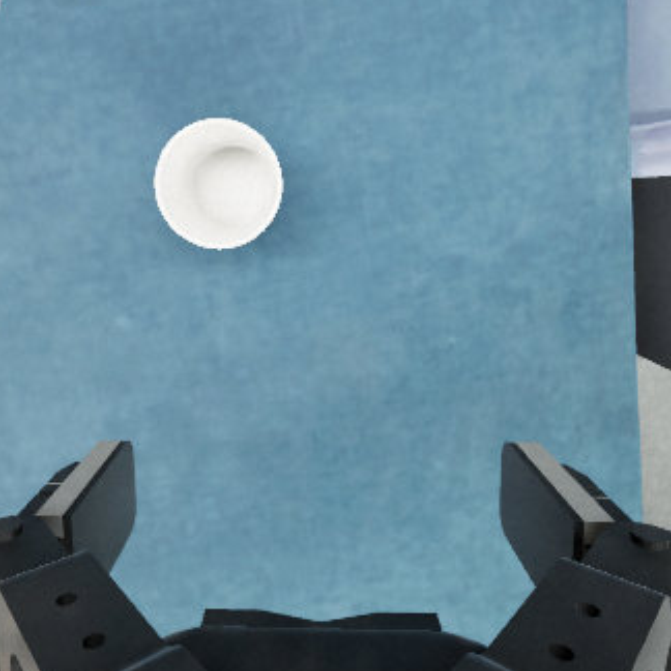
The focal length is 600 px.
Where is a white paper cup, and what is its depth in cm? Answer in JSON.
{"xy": [241, 193], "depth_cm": 42.1}
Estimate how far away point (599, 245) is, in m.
0.418
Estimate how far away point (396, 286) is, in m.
0.431
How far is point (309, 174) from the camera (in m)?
0.422
